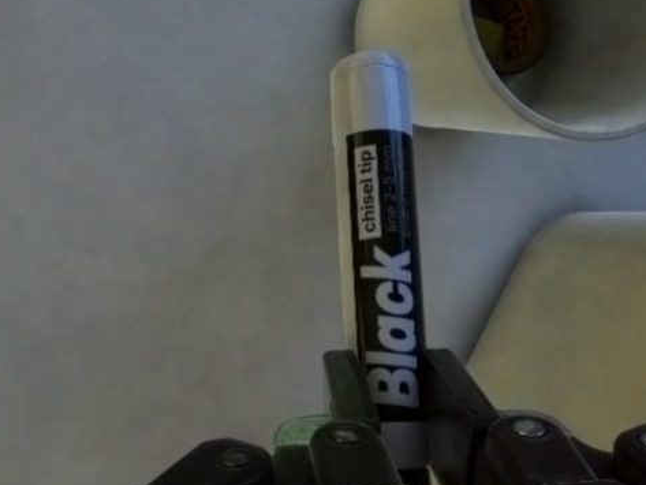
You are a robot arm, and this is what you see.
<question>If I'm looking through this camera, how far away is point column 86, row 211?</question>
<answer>roughly 29 centimetres</answer>
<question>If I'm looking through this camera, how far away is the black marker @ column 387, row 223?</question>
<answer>roughly 17 centimetres</answer>
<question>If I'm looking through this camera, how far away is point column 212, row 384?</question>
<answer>roughly 31 centimetres</answer>
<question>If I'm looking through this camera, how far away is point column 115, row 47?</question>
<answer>roughly 28 centimetres</answer>
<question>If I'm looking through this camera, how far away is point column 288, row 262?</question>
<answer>roughly 31 centimetres</answer>
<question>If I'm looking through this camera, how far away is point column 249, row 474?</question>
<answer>roughly 11 centimetres</answer>
